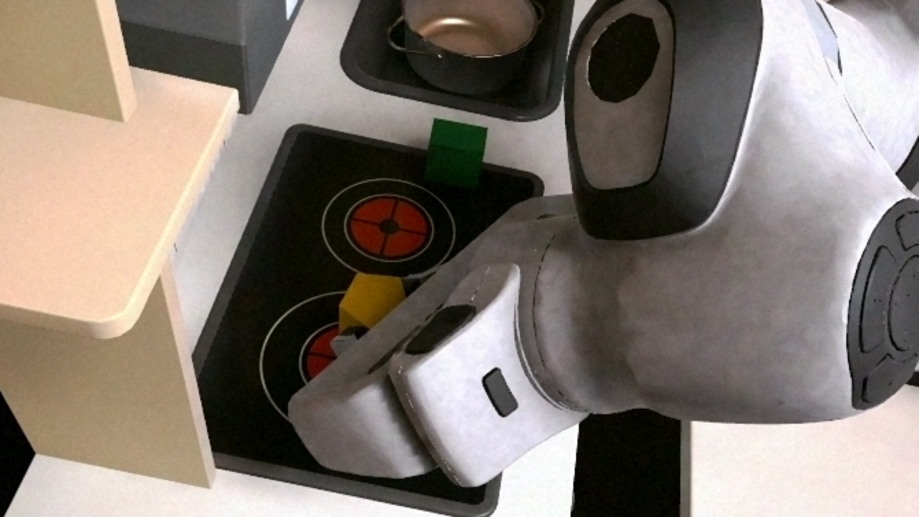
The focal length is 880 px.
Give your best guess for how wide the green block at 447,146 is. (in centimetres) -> Around 3.8 cm.
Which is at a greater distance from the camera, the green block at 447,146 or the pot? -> The pot.
